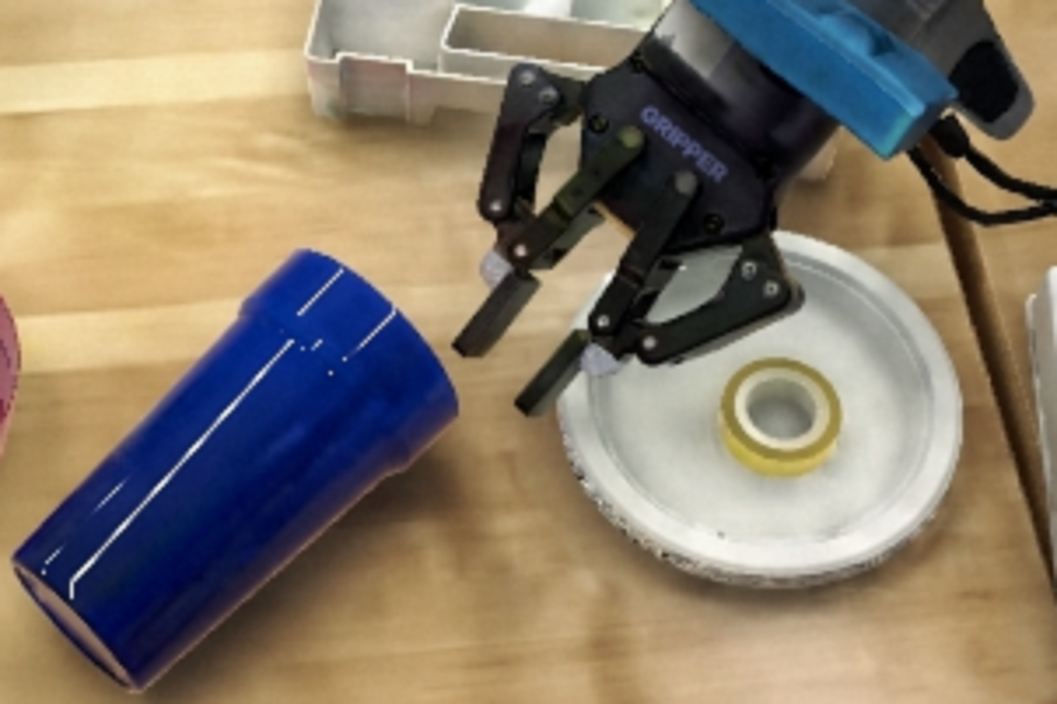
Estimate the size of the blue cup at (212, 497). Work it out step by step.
Real size ≈ 16.1 cm
Opposite edges: (70, 640), (398, 312)
Size in the image = √((398 − 70)² + (640 − 312)²) = 464 px
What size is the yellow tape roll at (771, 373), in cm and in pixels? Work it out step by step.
Real size ≈ 4.5 cm
Opposite edges: (721, 403), (839, 432)
Size in the image = √((839 − 721)² + (432 − 403)²) = 122 px
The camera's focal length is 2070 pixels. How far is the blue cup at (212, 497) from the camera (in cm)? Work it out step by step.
Distance = focal length × real size / size in the image = 2070 × 16.1 / 464 = 71.8 cm
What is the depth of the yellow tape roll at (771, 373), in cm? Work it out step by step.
Distance = focal length × real size / size in the image = 2070 × 4.5 / 122 = 76.4 cm
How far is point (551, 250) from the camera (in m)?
0.763
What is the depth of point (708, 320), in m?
0.719
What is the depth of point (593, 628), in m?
0.754
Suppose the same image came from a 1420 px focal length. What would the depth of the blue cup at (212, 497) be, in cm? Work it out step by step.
Distance = focal length × real size / size in the image = 1420 × 16.1 / 464 = 49.3 cm
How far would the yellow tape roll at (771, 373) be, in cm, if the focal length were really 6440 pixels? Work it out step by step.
Distance = focal length × real size / size in the image = 6440 × 4.5 / 122 = 237.5 cm
